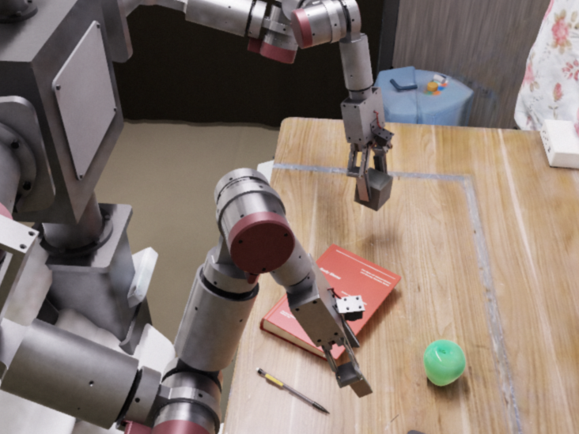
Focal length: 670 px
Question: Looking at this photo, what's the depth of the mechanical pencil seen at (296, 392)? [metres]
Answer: 1.126

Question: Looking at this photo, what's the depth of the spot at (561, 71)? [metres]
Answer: 1.657

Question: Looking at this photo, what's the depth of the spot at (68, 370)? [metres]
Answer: 0.700

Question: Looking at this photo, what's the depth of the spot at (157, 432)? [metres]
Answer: 0.711

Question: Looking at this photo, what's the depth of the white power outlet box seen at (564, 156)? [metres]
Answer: 1.577

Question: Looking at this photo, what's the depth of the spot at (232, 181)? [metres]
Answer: 0.706

